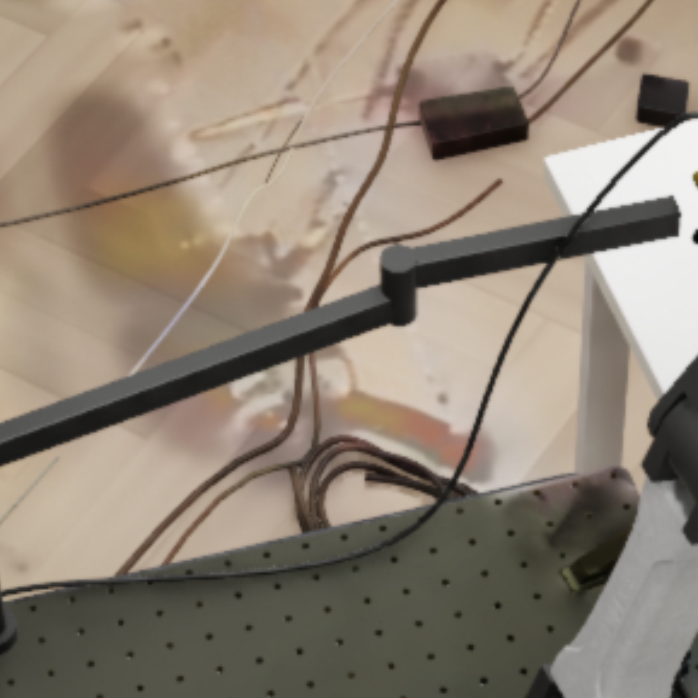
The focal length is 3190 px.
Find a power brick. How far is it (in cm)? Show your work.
Pixel: (481, 131)
Edges: (423, 131), (523, 109)
Size in pixels = √((523 − 423)² + (131 − 109)²) = 102 px
Actual size ≈ 11.9 cm
Distance = focal length × actual size / size in pixels = 3190 × 11.9 / 102 = 372.2 cm
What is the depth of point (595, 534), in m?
2.376
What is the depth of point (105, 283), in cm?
358.2
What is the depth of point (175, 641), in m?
2.349
